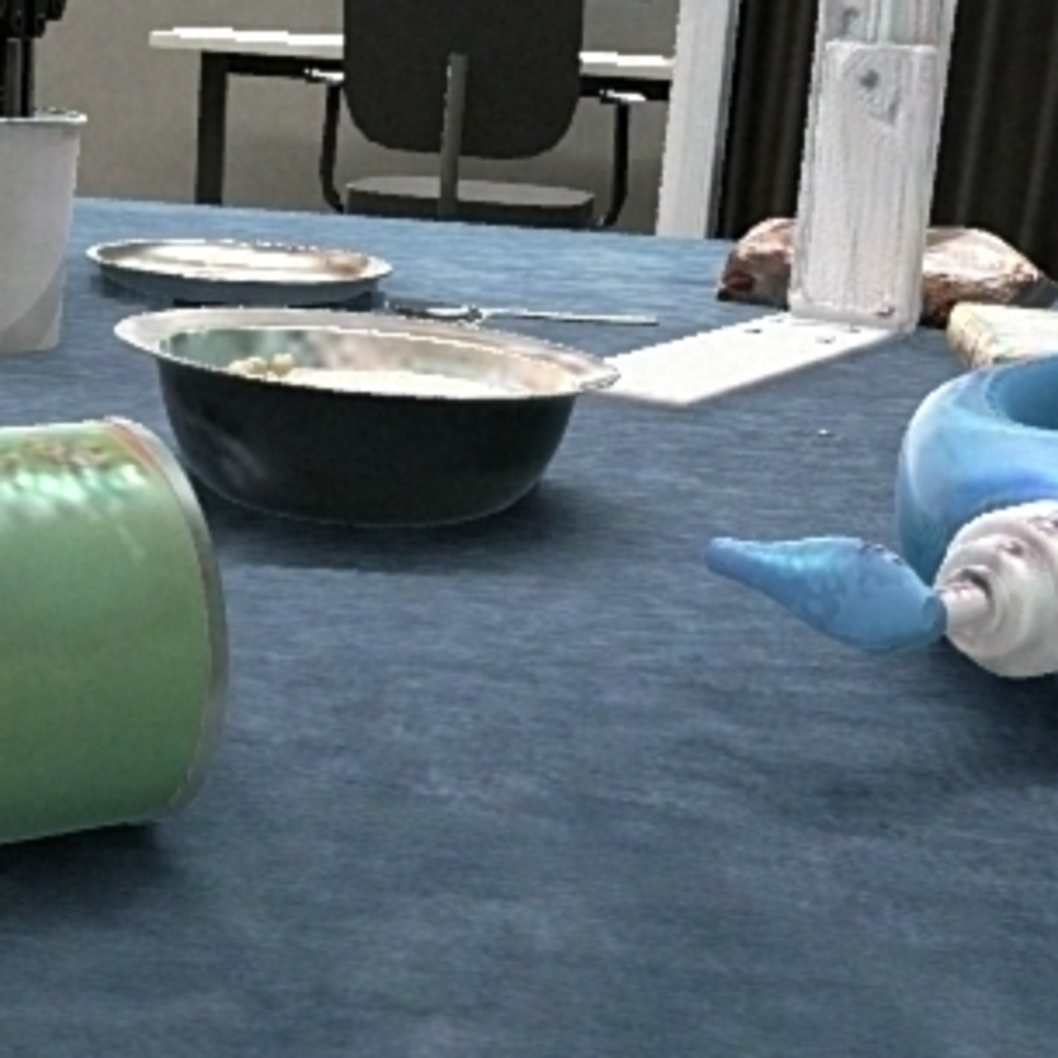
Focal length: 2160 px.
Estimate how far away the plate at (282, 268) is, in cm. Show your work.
True size ≈ 12.8 cm
Edges: (104, 272), (391, 272)
Size in pixels = 391 − 104 = 287 px
Distance = focal length × true size / size in pixels = 2160 × 12.8 / 287 = 96.3 cm
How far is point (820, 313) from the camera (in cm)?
96.7
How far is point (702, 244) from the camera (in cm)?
130.7
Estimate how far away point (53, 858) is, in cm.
34.3
